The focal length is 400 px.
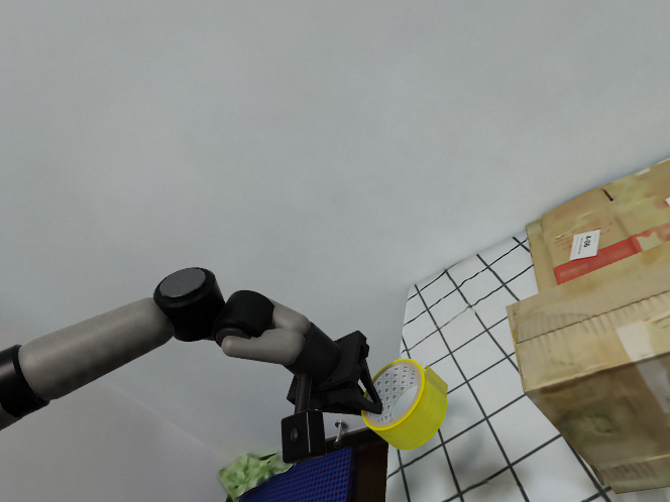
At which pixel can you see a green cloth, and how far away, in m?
[251,478], 1.594 m

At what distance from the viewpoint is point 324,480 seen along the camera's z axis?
4.564 feet

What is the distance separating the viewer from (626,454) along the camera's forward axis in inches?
14.06

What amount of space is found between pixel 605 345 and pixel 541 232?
1.530ft

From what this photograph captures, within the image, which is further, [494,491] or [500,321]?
[500,321]

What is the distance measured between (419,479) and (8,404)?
1.624 ft

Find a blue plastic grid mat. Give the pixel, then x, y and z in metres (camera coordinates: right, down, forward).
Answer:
(321,501), at (-0.044, 0.857, 1.333)

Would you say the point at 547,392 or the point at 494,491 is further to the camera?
the point at 494,491

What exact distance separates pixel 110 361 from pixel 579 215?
0.721 metres

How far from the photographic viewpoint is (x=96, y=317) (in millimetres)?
395

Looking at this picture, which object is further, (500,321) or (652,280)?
(500,321)

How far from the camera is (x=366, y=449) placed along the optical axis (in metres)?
1.395

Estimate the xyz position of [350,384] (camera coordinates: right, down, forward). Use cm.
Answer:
(1.8, 14.8, 43.2)

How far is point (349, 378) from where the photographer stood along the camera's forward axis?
1.337ft

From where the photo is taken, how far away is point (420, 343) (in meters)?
0.761

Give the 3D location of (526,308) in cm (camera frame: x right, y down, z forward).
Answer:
(19.5, 5.9, 39.2)

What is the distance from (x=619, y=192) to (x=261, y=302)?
2.012 ft

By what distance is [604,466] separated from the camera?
37.4 cm

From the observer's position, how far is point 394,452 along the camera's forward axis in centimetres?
62.4
